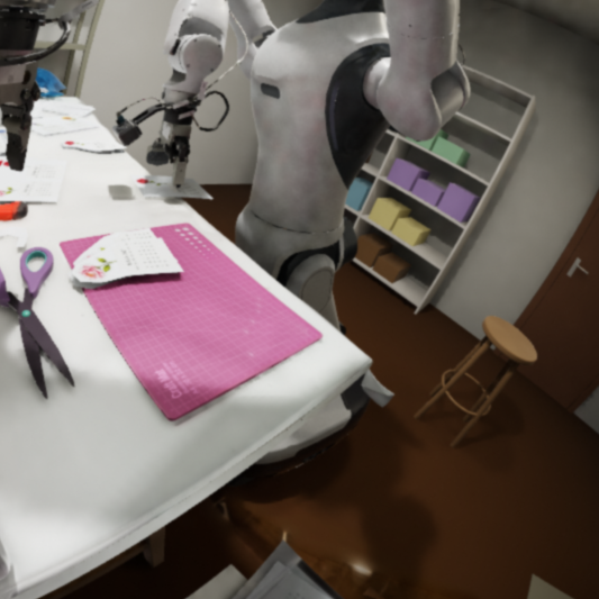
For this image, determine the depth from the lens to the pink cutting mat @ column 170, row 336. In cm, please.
33.8cm
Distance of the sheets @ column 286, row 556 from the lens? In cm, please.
40.2cm
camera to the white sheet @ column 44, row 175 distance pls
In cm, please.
50.0cm
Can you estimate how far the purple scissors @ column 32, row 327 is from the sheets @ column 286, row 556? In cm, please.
43.3cm
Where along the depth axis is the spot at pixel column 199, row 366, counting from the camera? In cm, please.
32.0cm
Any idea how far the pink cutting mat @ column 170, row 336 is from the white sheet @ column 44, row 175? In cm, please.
46.5cm
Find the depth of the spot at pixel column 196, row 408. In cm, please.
28.3cm
